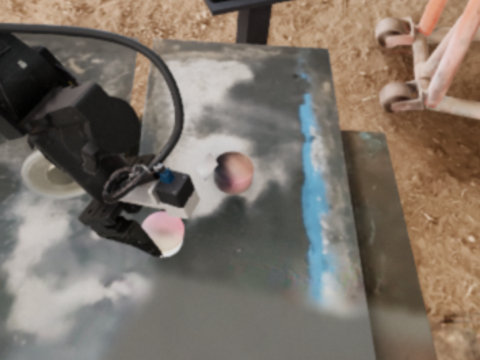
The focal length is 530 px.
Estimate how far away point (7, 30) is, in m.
0.52
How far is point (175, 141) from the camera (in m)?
0.56
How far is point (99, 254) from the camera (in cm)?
70.0
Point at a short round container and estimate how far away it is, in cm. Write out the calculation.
Pixel: (231, 171)
Opposite edges: (199, 172), (253, 172)
Apparent span = 253 − 199 = 54 px
Real span ≈ 7.8 cm
Distance = focal length × real span / apparent span = 530 × 7.8 / 54 = 76.6 cm
